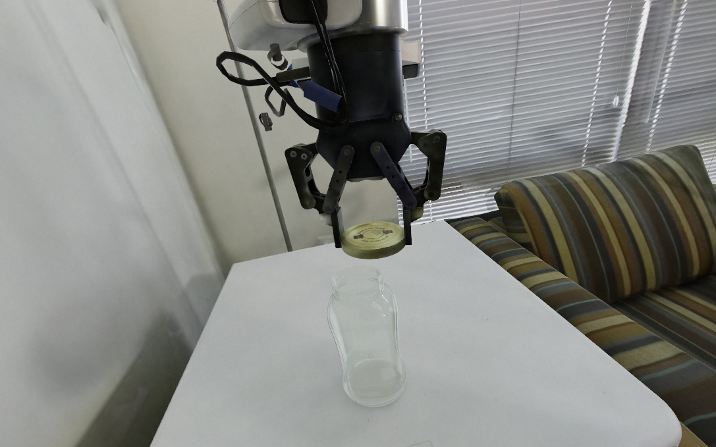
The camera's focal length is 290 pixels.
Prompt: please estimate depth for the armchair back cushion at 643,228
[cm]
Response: 76.4 cm.

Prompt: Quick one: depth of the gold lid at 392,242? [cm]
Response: 27.1 cm.

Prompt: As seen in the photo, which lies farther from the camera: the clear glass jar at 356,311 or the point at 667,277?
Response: The point at 667,277.

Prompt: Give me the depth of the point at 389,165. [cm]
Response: 25.0 cm.

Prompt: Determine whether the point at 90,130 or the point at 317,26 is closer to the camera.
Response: The point at 317,26.

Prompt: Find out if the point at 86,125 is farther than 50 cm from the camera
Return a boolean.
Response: True

